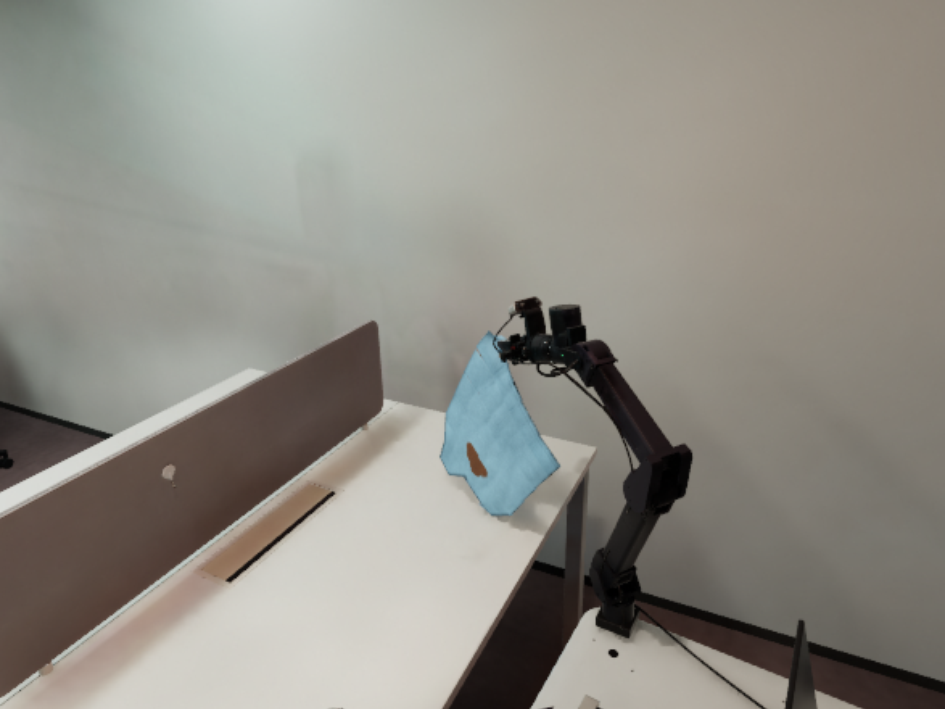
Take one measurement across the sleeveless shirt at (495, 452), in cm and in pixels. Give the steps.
True span: about 33.6 cm
Edge pixels: (462, 373), (519, 507)
Span in the image = sqrt((519 - 462)^2 + (507 - 373)^2) = 146 px
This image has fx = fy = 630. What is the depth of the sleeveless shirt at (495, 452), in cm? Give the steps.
Depth = focal length * true span / span in the image = 630 * 33.6 / 146 = 145.0 cm
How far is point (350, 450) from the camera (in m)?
1.879
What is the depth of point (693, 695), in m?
1.082
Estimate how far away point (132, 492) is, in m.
1.270
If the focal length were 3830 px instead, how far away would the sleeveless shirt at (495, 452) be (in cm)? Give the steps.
Depth = focal length * true span / span in the image = 3830 * 33.6 / 146 = 881.4 cm
